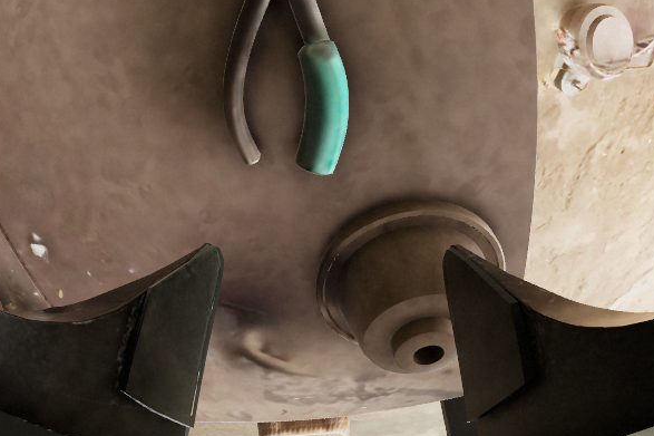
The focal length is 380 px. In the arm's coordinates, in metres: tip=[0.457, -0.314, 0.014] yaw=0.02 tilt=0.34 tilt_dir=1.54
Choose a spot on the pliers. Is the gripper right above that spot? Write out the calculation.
Pliers: pixel (318, 46)
Where the gripper would land: (329, 173)
Error right in the image ≈ -0.003 m
Error up in the image ≈ 0.063 m
Image right, in the arm's axes = (cos(yaw), sin(yaw)) = (cos(0.02), sin(0.02)) = (1.000, 0.020)
Image up, in the arm's axes = (-sin(yaw), cos(yaw)) = (-0.020, 1.000)
Move = error right × image right + error up × image up = -0.003 × (1.000, 0.020) + 0.063 × (-0.020, 1.000) = (-0.004, 0.063) m
Goal = tip + move = (0.457, -0.314) + (-0.004, 0.063) = (0.453, -0.251) m
Length of the move = √((-0.004)² + 0.063²) = 0.063 m
Lined up (within 0.02 m)? 0.063 ≥ 0.02, so no
